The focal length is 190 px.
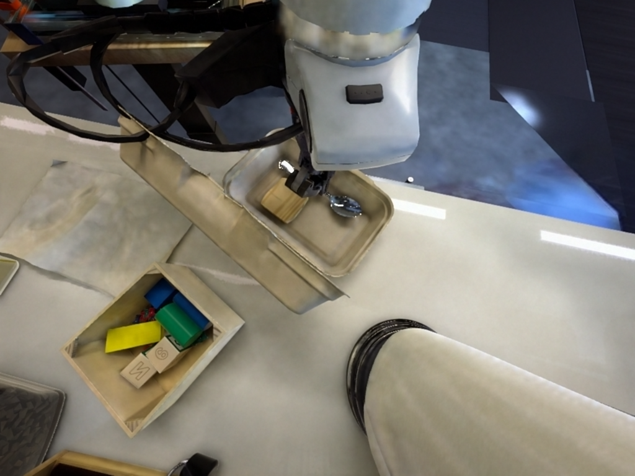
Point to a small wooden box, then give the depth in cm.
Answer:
(175, 380), 25.7 cm

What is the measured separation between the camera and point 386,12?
0.273ft

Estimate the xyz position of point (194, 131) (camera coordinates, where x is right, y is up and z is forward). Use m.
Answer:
(-0.478, 0.413, 0.734)

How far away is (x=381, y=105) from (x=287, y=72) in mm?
63

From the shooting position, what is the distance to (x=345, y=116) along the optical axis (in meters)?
0.101

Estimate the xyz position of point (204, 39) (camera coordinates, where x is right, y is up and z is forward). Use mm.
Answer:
(-274, 482, 458)

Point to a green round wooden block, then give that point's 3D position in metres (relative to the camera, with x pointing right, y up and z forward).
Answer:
[185,332], at (-0.170, -0.122, 0.243)

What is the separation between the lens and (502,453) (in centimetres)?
8.3

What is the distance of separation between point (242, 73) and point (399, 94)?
0.379ft

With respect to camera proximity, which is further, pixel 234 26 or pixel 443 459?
pixel 234 26

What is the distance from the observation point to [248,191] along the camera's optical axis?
1.088 ft

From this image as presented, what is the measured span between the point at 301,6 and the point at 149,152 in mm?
131

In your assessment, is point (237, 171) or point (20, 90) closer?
point (20, 90)

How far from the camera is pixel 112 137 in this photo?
12.4 centimetres

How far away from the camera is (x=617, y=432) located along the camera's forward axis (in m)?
0.075

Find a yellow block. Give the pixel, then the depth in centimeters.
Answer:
(121, 339), 24.5 centimeters

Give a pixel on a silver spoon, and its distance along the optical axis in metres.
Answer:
(353, 207), 0.311 metres

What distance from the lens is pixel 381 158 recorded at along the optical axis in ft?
0.365

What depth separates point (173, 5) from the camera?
453mm

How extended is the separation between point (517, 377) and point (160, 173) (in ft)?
0.897
